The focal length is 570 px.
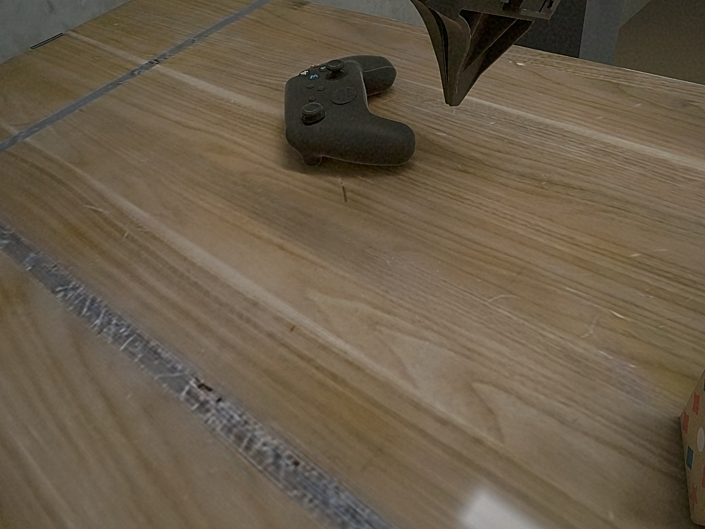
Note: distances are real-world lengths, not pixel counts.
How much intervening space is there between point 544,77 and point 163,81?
421 mm

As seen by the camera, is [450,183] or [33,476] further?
[450,183]

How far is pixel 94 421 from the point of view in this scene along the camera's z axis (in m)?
0.349

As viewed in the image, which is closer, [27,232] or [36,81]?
[27,232]

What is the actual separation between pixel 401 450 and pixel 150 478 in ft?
0.464

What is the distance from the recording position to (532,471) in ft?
0.946

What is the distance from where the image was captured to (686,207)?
0.398 m

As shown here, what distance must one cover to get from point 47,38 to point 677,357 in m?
0.881

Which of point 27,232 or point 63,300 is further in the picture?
point 27,232

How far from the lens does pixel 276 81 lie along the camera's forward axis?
2.031ft

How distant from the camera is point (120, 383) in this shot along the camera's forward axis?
0.367 metres

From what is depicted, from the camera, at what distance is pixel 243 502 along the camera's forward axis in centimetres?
30.0

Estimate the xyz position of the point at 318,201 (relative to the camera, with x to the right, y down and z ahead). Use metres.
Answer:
(-0.028, -0.052, 0.465)

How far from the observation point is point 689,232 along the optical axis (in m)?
0.382

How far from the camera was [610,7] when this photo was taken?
0.819 metres

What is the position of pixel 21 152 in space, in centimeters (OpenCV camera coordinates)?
(-34.8, -11.7, 59.6)

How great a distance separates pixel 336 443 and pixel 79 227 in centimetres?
31.6

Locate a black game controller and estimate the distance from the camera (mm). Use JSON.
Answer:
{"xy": [324, 119], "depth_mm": 467}
